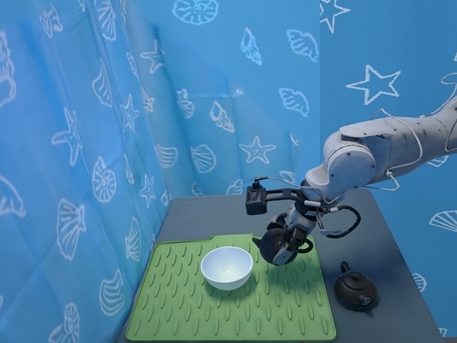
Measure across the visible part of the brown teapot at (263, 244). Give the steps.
Actual span ≈ 5.9 cm
Opposite edges: (254, 237), (275, 255)
Span in the image = √((275 - 254)² + (255 - 237)²) = 28 px
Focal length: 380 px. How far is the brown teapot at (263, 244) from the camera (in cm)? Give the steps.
Distance from the camera = focal length · actual span / span in the image = 380 · 5.9 / 28 = 80.1 cm
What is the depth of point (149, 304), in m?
0.821
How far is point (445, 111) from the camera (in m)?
0.742
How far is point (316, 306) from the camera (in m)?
0.752
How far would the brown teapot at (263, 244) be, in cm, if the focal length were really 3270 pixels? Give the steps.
Distance from the camera = focal length · actual span / span in the image = 3270 · 5.9 / 28 = 689.0 cm
